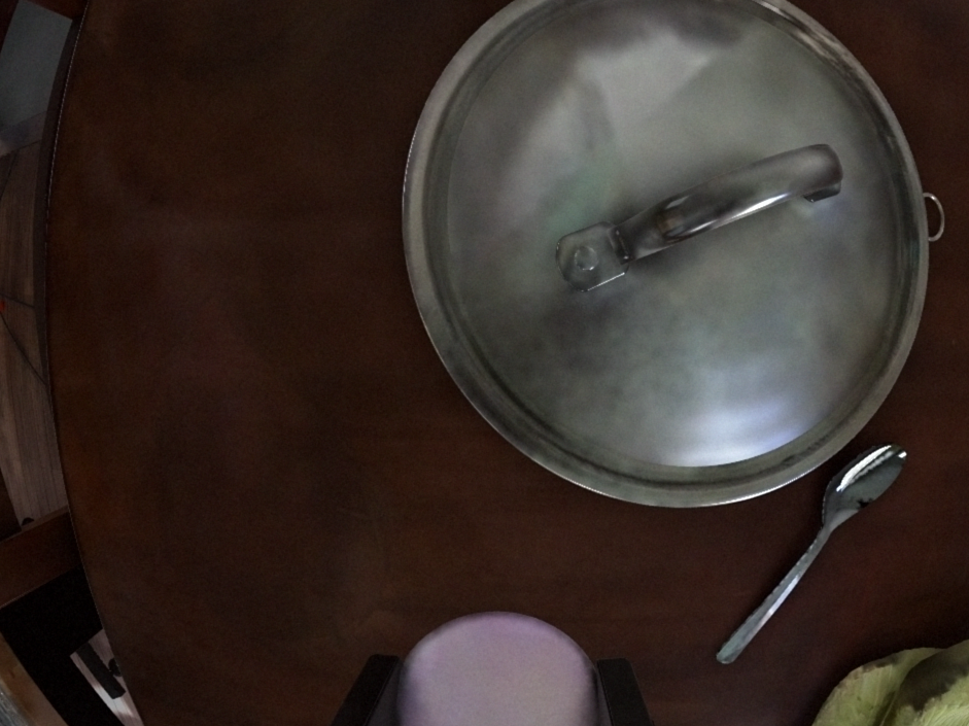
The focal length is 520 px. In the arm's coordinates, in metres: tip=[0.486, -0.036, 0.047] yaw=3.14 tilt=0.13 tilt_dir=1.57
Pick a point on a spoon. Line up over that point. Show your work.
Spoon: at (843, 500)
Going straight down, the gripper lands at: (512, 508)
Error right in the picture ≈ 0.151 m
Error up in the picture ≈ -0.004 m
Picture right, in the arm's axes = (cos(yaw), sin(yaw)) = (cos(3.14), sin(3.14)) = (-1.000, 0.002)
Picture up, in the arm's axes = (-sin(yaw), cos(yaw)) = (-0.002, -1.000)
Move = error right · picture right + error up · picture up = 0.151 · (-1.000, 0.002) + (-0.004) · (-0.002, -1.000) = (-0.151, 0.004) m
Goal = tip + move = (0.486, -0.036) + (-0.151, 0.004) = (0.335, -0.032) m
Length of the move = √((-0.151)² + 0.004²) = 0.151 m
Lined up before moving (within 0.02 m)? 0.151 ≥ 0.02, so no
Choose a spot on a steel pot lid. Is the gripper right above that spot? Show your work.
Steel pot lid: at (739, 195)
Going straight down, the gripper lands at: (512, 508)
Error right in the picture ≈ 0.055 m
Error up in the picture ≈ 0.107 m
Picture right, in the arm's axes = (cos(yaw), sin(yaw)) = (cos(3.14), sin(3.14)) = (-1.000, 0.002)
Picture up, in the arm's axes = (-sin(yaw), cos(yaw)) = (-0.002, -1.000)
Move = error right · picture right + error up · picture up = 0.055 · (-1.000, 0.002) + 0.107 · (-0.002, -1.000) = (-0.055, -0.107) m
Goal = tip + move = (0.486, -0.036) + (-0.055, -0.107) = (0.431, -0.143) m
Length of the move = √((-0.055)² + (-0.107)²) = 0.120 m
Lined up (within 0.02 m)? 0.120 ≥ 0.02, so no
